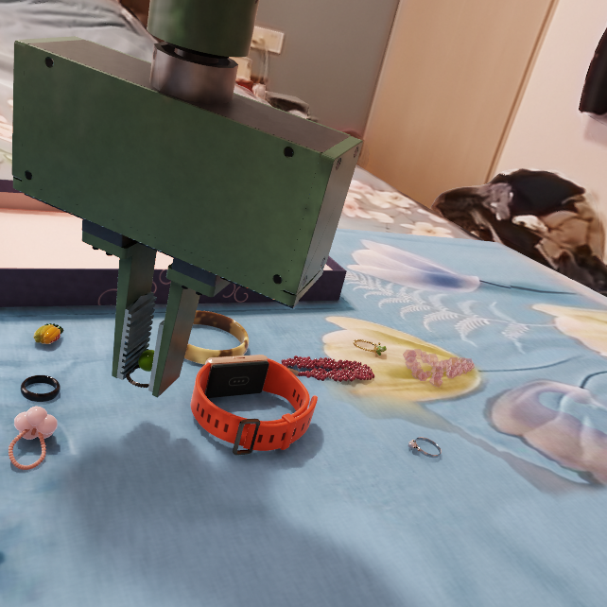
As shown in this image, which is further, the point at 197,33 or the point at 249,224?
the point at 249,224

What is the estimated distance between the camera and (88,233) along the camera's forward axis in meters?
0.31

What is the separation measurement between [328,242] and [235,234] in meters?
0.05

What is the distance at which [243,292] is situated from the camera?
0.55 meters

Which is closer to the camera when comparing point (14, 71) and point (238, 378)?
point (14, 71)

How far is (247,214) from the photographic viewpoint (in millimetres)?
274

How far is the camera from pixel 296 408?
41.7 centimetres

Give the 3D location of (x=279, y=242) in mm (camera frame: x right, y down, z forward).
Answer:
(-10, -26, 274)

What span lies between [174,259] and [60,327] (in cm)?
17.2

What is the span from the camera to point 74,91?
0.28m

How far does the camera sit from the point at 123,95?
10.73 inches

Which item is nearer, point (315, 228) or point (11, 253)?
point (315, 228)

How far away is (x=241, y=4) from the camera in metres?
0.25

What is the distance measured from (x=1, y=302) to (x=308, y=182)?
291mm

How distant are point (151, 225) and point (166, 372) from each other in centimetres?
9.0

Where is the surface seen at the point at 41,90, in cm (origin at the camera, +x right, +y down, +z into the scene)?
(-11.7, -9.5, 28.6)

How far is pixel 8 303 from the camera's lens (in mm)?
452

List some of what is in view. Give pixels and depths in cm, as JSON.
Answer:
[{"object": "pink bead bracelet", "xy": [458, 368], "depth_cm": 52.5}, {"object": "pink bead ring", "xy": [45, 427], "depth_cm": 33.4}, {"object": "orange smartwatch", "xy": [253, 434], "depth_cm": 36.7}, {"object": "black ring", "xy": [39, 379], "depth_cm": 38.4}, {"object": "dark red beaded bracelet", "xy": [361, 373], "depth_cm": 48.1}]
